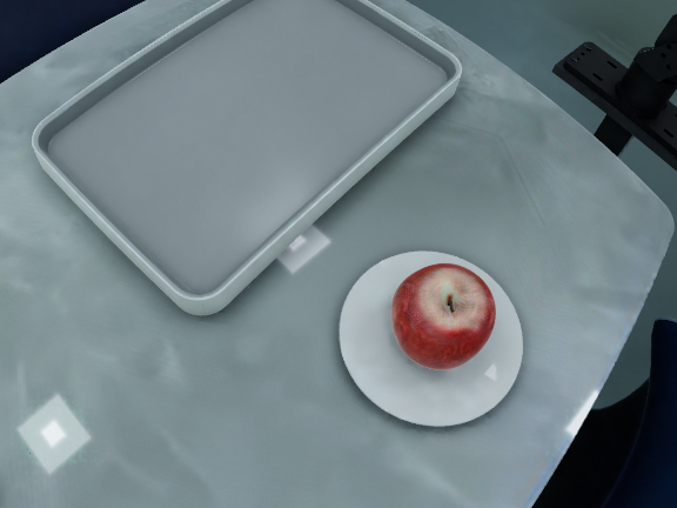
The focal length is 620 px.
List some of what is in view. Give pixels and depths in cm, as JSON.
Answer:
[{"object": "red apple", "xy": [462, 315], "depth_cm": 44.4}, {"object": "grey tray", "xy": [182, 127], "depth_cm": 58.2}]

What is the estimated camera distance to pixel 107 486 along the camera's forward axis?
1.421 ft

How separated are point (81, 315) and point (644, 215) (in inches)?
22.22

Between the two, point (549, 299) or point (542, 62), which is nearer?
point (549, 299)

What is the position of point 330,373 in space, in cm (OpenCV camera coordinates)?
(-0.7, 9.7, 49.4)

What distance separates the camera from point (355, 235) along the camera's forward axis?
558 millimetres

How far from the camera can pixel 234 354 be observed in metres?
0.495

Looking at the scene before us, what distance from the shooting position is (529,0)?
191.9cm

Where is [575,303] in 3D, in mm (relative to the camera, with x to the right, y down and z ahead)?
(219, 47, 542)

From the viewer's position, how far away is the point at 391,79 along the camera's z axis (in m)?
0.637

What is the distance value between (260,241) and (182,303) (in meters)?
0.087

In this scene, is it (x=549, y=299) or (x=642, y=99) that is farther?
(x=642, y=99)

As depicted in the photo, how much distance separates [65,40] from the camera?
0.783 m

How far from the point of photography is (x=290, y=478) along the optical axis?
0.450 meters

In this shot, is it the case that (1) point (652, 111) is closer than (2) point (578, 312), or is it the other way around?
(2) point (578, 312)

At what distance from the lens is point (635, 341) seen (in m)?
1.325

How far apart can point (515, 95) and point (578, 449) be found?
18.12 inches

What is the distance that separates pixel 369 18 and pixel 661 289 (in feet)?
3.686
